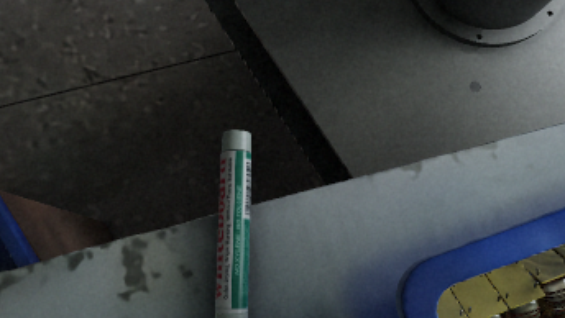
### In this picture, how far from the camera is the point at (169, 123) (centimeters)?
105.6 centimeters

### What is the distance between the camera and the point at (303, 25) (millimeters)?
653 millimeters

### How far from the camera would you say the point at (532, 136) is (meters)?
0.323 meters

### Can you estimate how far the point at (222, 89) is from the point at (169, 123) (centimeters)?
11.9 centimeters

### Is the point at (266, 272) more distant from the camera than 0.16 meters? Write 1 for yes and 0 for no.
1

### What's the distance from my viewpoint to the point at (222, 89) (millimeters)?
1074 millimeters

